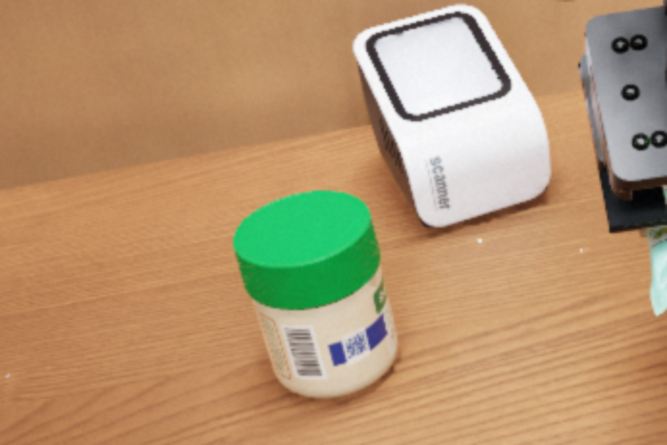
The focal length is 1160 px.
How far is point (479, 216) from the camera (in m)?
0.695
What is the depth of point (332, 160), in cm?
77.7
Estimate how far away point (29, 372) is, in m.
0.630
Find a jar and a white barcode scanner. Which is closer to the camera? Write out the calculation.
Jar: at (309, 338), depth: about 54.8 cm
White barcode scanner: at (453, 166), depth: about 66.2 cm
Depths: 54.8 < 66.2
Answer: jar
